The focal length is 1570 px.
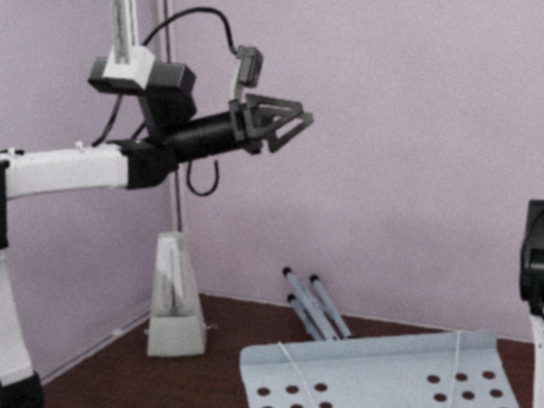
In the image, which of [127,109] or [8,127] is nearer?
[8,127]

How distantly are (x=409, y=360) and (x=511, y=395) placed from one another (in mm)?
167

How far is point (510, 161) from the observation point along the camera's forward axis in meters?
2.58

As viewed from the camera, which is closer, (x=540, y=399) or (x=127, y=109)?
(x=540, y=399)

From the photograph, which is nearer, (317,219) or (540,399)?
(540,399)

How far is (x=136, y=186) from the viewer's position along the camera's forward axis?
2.20 m

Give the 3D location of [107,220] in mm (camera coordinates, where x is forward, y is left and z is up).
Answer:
(2750, 286, -28)

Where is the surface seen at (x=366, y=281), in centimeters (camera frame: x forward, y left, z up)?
(278.4, -16.8, -13.8)

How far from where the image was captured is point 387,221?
2728 millimetres

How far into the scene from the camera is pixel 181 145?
2232mm

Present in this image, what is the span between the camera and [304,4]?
2.68 meters

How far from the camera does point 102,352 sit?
2.71m

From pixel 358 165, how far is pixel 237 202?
26.6cm

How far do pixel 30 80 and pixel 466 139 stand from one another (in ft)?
2.36

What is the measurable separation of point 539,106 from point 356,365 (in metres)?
0.52

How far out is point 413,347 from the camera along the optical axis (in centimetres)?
241.1

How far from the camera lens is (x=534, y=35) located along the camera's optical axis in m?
2.50

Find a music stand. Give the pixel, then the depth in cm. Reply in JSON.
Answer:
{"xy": [366, 386], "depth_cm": 235.4}

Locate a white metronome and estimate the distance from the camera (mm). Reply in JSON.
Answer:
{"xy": [168, 334], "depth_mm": 2668}
